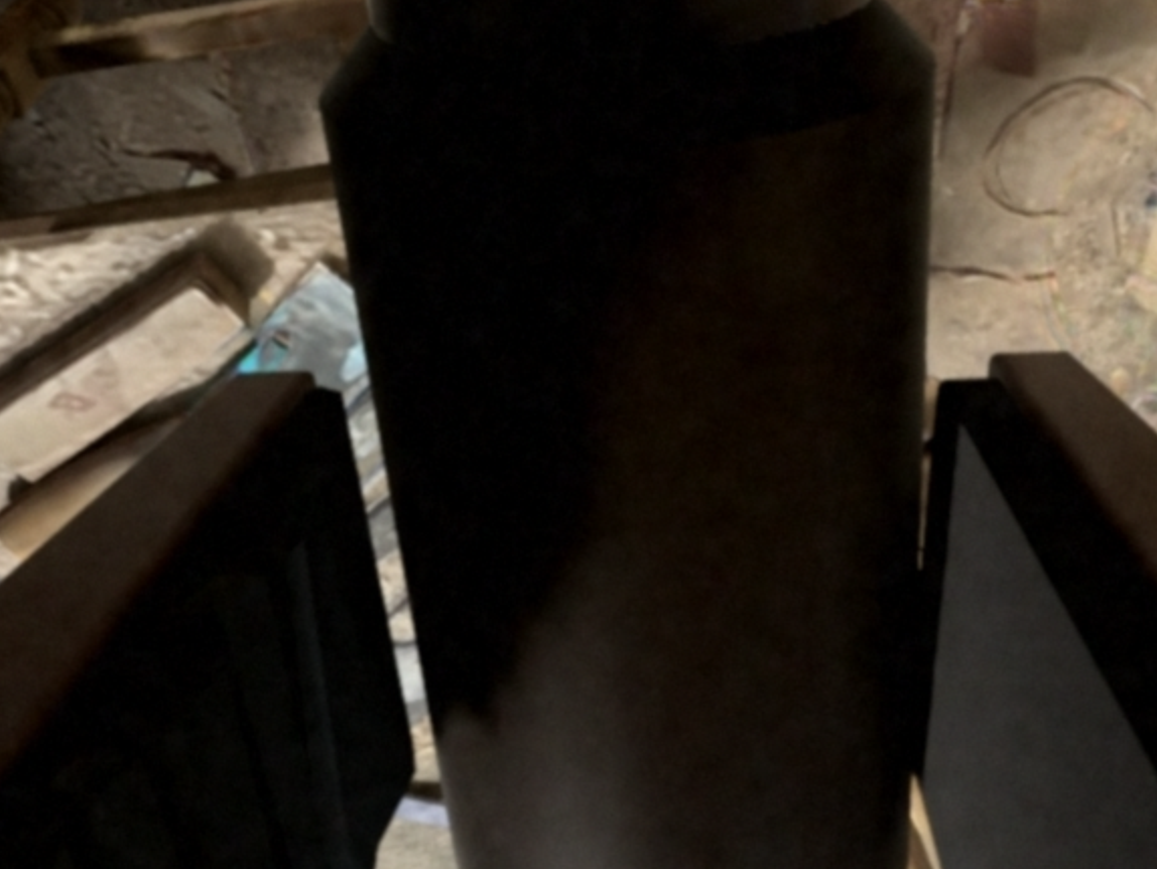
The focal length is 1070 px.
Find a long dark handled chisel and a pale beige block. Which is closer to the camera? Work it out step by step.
Long dark handled chisel: pixel (710, 192), depth ~ 3.7 cm
Pale beige block: pixel (178, 303), depth ~ 44.5 cm
Comparison: 3.7 < 44.5
Closer: long dark handled chisel
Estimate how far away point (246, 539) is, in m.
0.045
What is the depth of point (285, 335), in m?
0.482
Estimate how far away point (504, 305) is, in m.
0.039
